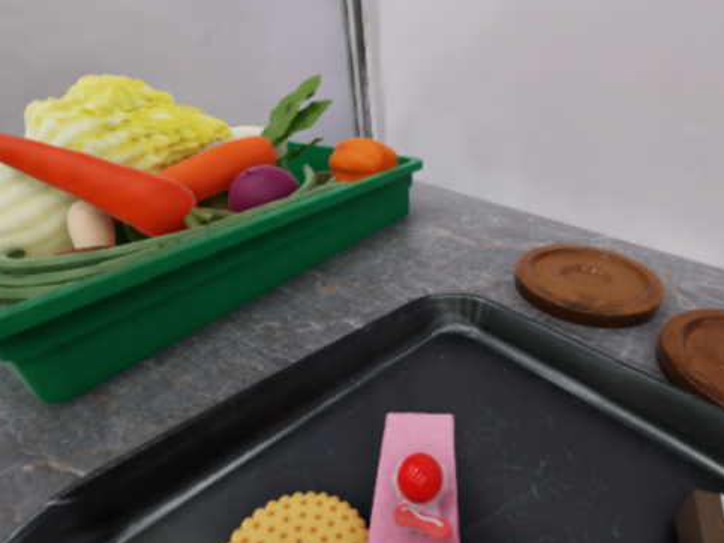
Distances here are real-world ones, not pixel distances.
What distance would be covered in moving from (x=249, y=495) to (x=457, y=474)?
8.6 centimetres

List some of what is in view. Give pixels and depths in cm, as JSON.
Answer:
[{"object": "orange carrot", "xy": [221, 161], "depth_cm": 35.6}, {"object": "orange red vegetable", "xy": [93, 182], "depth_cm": 28.7}, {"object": "green vegetable basket", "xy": [59, 365], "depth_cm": 22.6}, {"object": "brown coaster", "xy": [630, 284], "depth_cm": 25.7}]

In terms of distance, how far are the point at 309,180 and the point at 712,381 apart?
0.33m

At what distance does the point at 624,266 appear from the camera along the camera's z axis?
0.919 ft

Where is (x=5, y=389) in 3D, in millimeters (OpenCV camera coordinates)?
(-191, 66, 253)

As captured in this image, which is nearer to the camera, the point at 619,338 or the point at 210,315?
the point at 619,338

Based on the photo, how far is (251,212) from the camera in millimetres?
304

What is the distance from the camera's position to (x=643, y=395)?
0.16 metres

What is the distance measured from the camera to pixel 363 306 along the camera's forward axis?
28.7cm

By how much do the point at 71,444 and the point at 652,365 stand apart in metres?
0.31

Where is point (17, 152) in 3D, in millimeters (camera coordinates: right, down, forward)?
(-211, -75, 289)

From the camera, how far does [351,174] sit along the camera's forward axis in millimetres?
403

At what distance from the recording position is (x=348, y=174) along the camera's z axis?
407 millimetres

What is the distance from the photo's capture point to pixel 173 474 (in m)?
0.17

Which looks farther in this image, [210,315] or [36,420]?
[210,315]

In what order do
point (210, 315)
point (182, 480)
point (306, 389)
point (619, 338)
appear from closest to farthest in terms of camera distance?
point (182, 480) → point (306, 389) → point (619, 338) → point (210, 315)

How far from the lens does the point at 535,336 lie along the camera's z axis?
0.20 m

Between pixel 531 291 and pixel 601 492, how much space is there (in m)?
0.14
